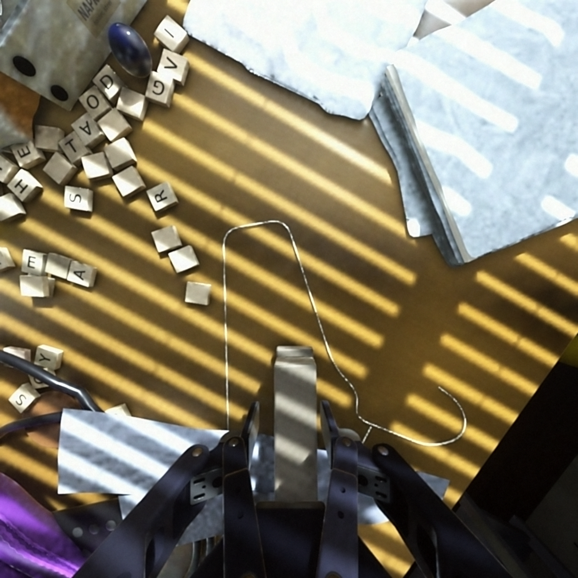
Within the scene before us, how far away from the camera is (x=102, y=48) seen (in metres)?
0.140

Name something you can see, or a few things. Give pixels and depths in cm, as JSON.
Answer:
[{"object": "letter tile", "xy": [93, 137], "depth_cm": 14.8}]

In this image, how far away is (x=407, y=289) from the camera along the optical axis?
0.519 ft

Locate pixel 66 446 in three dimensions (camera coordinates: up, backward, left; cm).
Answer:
(-13.6, -15.4, 19.3)

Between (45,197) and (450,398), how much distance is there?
1.350 ft

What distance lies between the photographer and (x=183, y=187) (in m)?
0.155

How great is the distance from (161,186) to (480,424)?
14.18 inches

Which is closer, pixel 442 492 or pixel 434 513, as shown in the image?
pixel 434 513

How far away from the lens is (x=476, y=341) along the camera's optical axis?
0.528 ft

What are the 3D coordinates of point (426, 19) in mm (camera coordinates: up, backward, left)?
(211, -139, -108)

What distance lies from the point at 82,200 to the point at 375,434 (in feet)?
1.112

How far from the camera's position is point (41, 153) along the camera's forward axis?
6.02 inches

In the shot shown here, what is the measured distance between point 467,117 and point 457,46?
1.88 inches

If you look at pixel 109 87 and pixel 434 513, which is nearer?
pixel 434 513

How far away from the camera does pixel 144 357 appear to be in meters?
0.170

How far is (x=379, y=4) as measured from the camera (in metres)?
0.136

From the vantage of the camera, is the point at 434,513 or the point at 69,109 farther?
the point at 69,109

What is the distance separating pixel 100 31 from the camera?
0.442 feet
